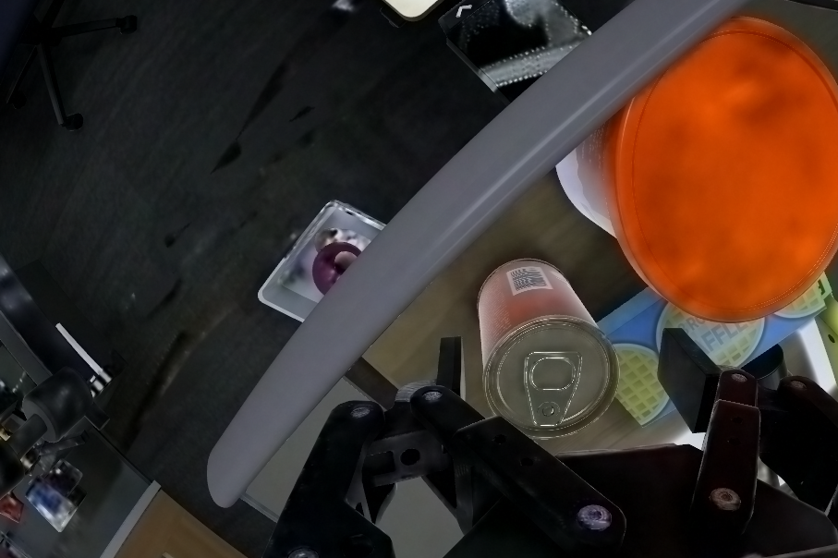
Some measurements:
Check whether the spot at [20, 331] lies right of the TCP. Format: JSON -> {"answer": false}
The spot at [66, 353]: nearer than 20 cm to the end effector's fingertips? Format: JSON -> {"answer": false}
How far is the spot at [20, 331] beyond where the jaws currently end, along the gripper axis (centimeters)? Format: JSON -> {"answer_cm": 1.6}
